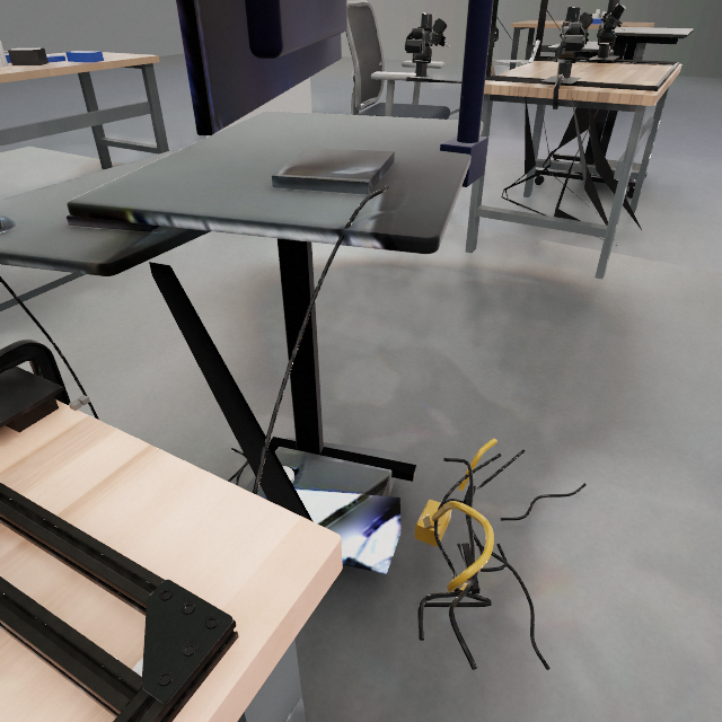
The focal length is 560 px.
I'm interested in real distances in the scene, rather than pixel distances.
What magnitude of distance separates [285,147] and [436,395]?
121.1cm

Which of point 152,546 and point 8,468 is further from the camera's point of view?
point 8,468

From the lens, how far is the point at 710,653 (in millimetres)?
1192

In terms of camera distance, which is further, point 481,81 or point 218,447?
point 218,447

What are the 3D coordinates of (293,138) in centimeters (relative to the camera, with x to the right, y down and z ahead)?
(-11.3, -37.5, 94.7)

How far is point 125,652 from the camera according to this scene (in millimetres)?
366

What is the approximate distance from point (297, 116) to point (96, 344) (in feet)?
4.959

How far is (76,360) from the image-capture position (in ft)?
7.003

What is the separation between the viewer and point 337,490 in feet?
4.748

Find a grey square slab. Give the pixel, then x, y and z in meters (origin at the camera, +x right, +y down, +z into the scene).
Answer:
(299,172), at (-0.078, -0.240, 0.714)

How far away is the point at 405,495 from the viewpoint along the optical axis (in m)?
1.564

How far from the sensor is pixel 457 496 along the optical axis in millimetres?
1560

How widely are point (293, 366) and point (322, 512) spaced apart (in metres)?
0.368

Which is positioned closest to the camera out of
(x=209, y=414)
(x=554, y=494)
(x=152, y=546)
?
(x=152, y=546)

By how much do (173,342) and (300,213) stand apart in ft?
5.753

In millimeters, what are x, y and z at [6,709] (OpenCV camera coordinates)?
(-213, 209, 338)

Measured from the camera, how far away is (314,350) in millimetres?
1375

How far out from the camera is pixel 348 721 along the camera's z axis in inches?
42.65
